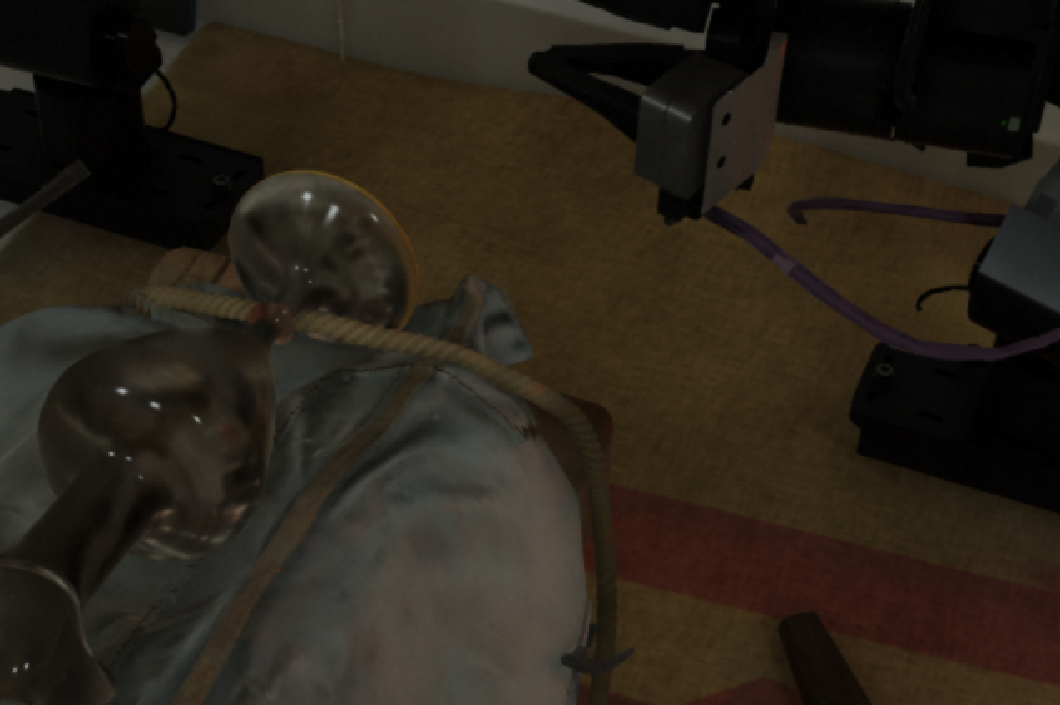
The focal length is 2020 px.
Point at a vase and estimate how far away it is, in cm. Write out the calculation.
Location: (192, 483)
Edges: (71, 365), (248, 523)
Apparent size = sqrt((248 - 71)^2 + (523 - 365)^2) = 237 px
Real size ≈ 8.4 cm
Distance = focal length * real size / apparent size = 2020 * 8.4 / 237 = 71.6 cm
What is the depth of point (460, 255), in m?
1.295
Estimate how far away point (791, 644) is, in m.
1.042
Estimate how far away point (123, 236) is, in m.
1.276
